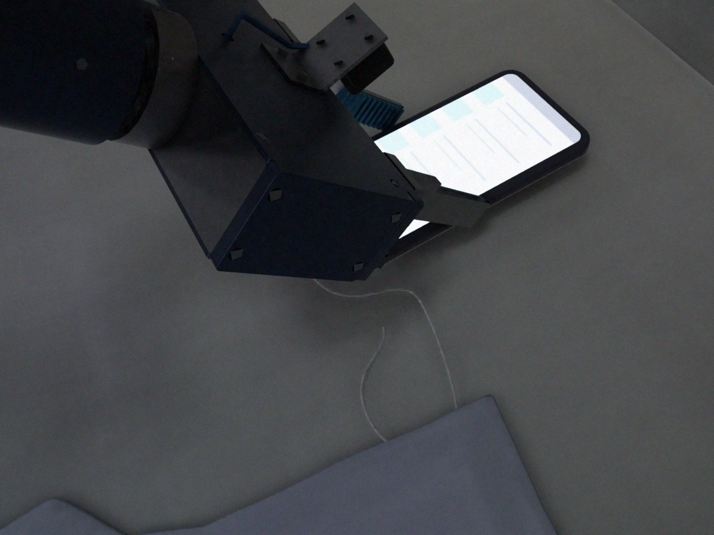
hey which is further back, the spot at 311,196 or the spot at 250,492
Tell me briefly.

It would be the spot at 250,492.

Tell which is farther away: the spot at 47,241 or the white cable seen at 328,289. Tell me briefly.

The more distant is the spot at 47,241.

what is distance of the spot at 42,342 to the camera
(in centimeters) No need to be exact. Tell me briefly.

Approximately 39 centimetres.

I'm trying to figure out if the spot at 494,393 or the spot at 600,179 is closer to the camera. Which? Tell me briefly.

The spot at 494,393 sits closer.

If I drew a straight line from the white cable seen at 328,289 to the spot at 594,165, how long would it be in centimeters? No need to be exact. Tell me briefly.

It comes to 17 centimetres.

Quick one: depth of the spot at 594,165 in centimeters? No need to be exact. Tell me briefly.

Its depth is about 41 centimetres.

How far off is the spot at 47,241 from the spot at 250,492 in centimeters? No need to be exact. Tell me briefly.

Estimated: 21 centimetres.

